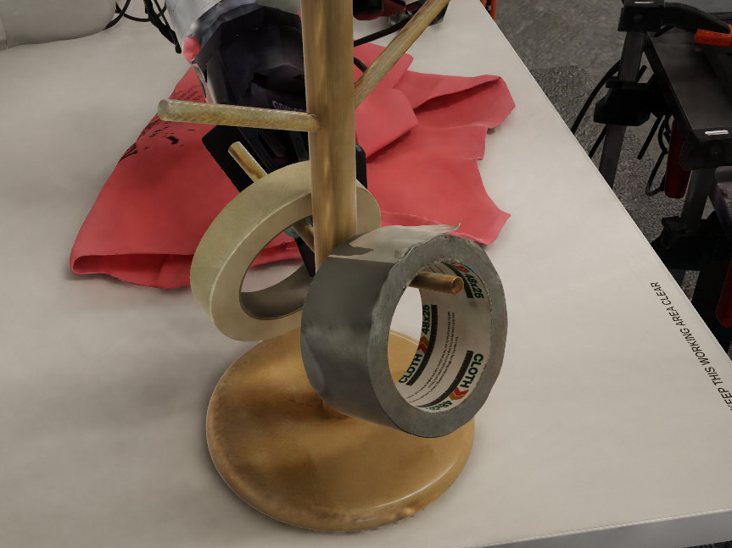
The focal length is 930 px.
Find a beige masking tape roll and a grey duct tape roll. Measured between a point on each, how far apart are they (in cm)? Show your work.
Beige masking tape roll: pixel (213, 285), depth ≈ 49.5 cm
Grey duct tape roll: pixel (347, 335), depth ≈ 44.0 cm
Gap in the image plane ≈ 7.3 cm
Depth gap = 49.5 - 44.0 = 5.5 cm
Distance = √(gap in the image plane² + depth gap²) = √(7.3² + 5.5²) = 9.1 cm
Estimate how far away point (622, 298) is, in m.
0.656
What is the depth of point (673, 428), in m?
0.564
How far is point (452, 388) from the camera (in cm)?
48.8
